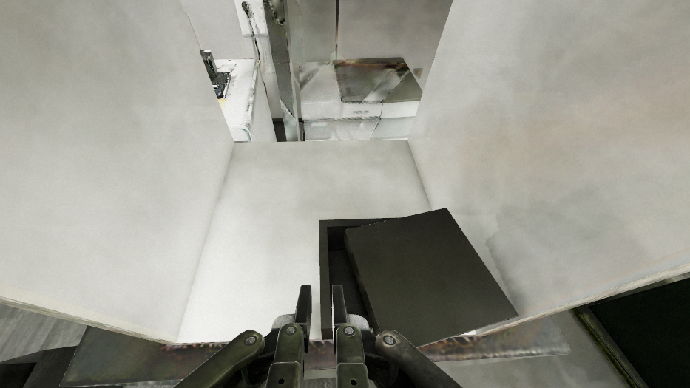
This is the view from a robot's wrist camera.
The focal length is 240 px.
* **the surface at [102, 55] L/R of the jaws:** Left
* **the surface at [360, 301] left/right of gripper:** Right
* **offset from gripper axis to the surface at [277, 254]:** Left by 5.3 cm / down by 2.6 cm
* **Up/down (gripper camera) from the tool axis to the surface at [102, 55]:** Up
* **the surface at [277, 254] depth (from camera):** 28.1 cm
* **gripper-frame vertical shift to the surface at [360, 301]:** Down by 5.6 cm
